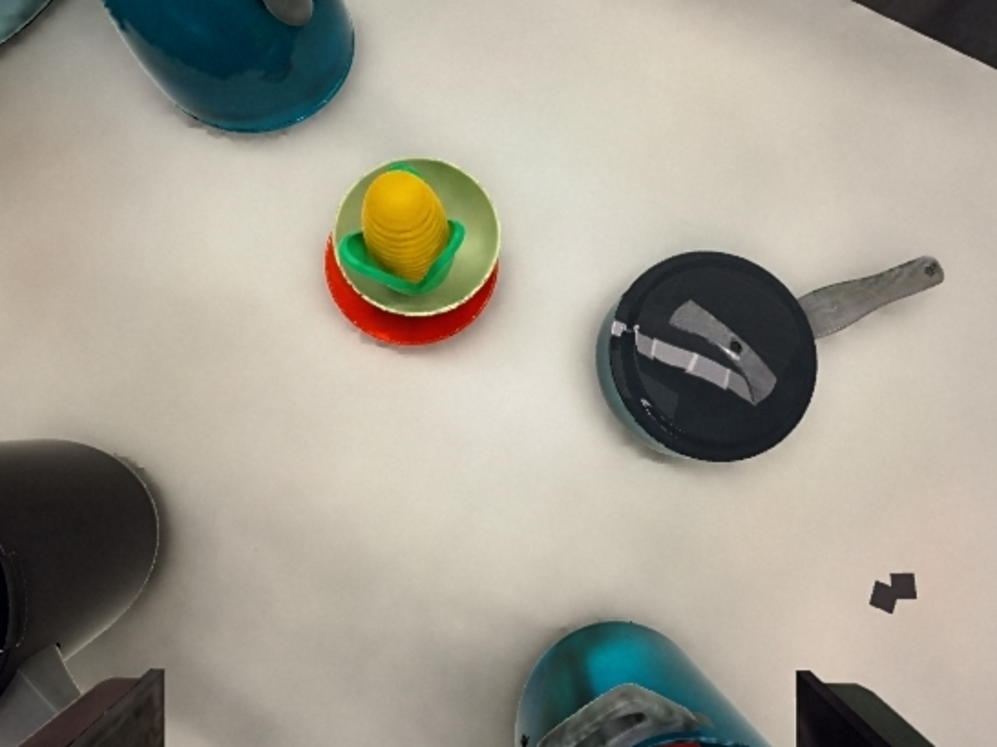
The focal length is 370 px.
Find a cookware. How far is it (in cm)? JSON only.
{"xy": [736, 364], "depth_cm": 17.9}
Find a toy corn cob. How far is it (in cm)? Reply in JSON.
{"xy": [411, 221], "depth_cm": 14.3}
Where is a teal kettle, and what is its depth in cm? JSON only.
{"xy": [185, 15], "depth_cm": 17.4}
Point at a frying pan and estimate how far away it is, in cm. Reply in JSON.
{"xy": [857, 302], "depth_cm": 20.6}
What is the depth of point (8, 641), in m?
0.123
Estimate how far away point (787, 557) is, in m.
0.214
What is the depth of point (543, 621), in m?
0.205
